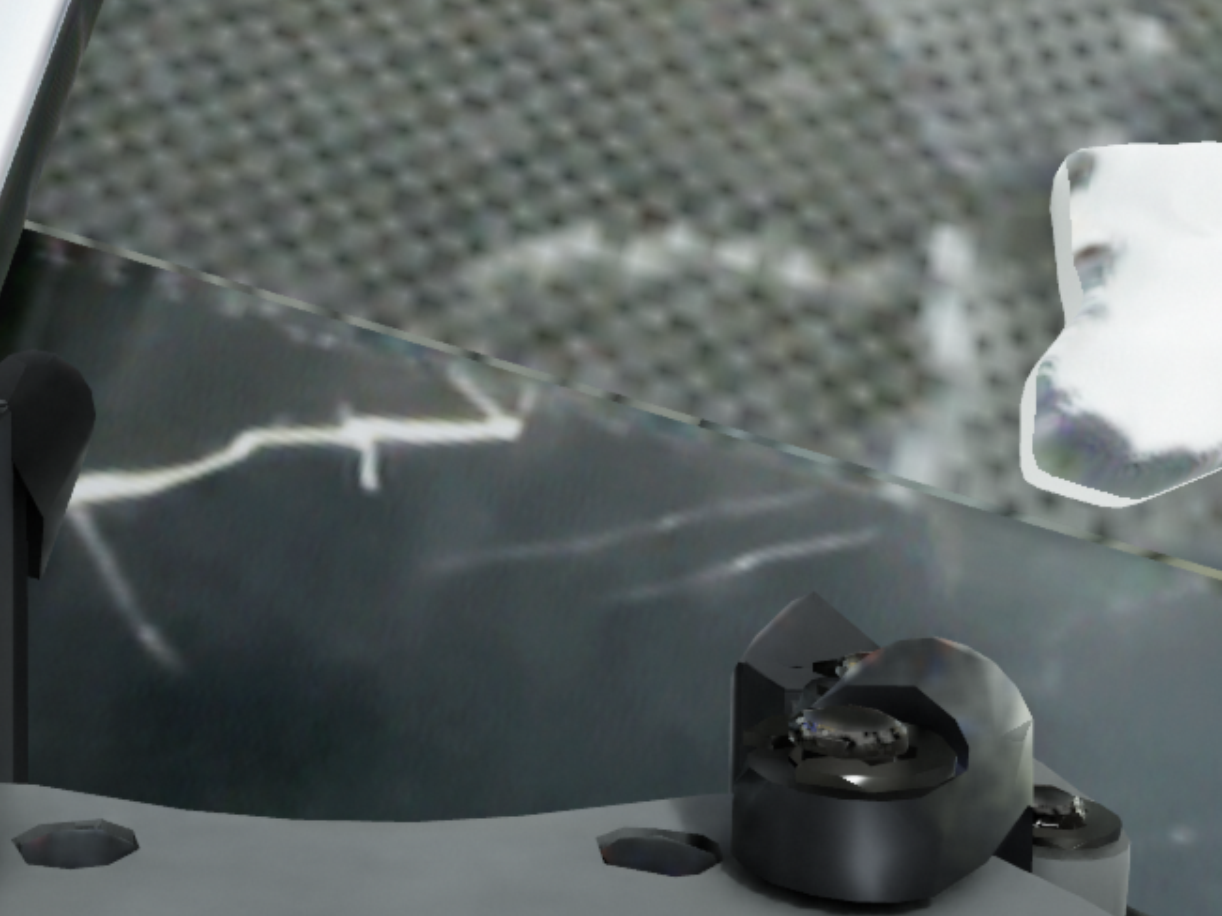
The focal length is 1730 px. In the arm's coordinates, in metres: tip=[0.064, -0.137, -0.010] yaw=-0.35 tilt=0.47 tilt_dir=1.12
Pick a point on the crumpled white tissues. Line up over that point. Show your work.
Crumpled white tissues: pixel (1187, 344)
Where the gripper would land: (376, 779)
Gap right in the image ≈ 0.105 m
Gap up in the image ≈ 0.053 m
Image right, in the arm's axes = (cos(yaw), sin(yaw)) = (cos(-0.35), sin(-0.35)) = (0.939, -0.343)
Image up, in the arm's axes = (-sin(yaw), cos(yaw)) = (0.343, 0.939)
Move = gap right × image right + gap up × image up = 0.105 × (0.939, -0.343) + 0.053 × (0.343, 0.939) = (0.117, 0.014) m
Target = tip + move = (0.064, -0.137) + (0.117, 0.014) = (0.181, -0.123) m
Length of the move = √(0.117² + 0.014²) = 0.118 m
Lined up before moving (within 0.02 m)? 0.118 ≥ 0.02, so no
